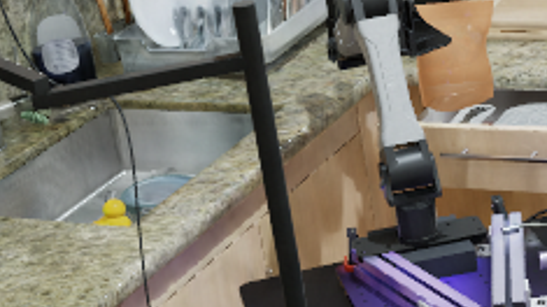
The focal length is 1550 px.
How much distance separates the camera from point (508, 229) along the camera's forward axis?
2.216 metres

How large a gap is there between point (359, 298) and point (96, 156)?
34.21 inches

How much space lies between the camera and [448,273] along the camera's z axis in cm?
228.2

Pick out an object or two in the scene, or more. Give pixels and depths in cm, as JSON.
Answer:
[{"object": "cutting board", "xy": [508, 10], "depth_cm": 301.2}, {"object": "orange sheet", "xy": [469, 70], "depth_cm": 270.7}]

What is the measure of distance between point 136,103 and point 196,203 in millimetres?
576

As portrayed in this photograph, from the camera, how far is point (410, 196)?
2.306m

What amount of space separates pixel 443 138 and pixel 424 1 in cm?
50.2

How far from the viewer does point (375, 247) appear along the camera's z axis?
2320 millimetres

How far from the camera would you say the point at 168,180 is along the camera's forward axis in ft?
9.308

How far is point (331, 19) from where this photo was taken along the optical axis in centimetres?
262.4

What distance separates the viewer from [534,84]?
2772 millimetres

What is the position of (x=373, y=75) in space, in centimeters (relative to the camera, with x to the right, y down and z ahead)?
(14.9, -11.6, 231.1)

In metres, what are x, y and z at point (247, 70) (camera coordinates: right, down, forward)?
(-0.030, -0.098, 1.835)

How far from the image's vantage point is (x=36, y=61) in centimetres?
296.7

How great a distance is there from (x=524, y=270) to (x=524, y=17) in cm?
85.3
